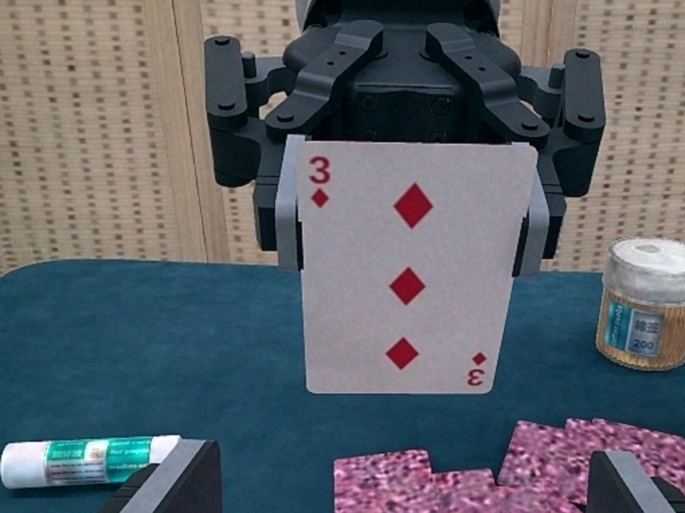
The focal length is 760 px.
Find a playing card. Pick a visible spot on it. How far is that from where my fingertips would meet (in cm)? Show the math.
Where the fingertips would meet: at (403, 486), depth ≈ 15.3 cm
Playing card: at (391, 231), depth ≈ 19.2 cm
Ahead = object depth − fingertip depth = 19.2 − 15.3 = 3.9 cm
Right of the fingertips ≈ -0.2 cm
Down from the fingertips ≈ -5.6 cm
Straight-line distance = √(ahead² + right² + down²) = √(3.9² + (-0.2)² + (-5.6)²) = 6.8 cm
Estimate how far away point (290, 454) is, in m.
0.469
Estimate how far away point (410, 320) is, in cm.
21.3
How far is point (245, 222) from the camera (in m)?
1.156
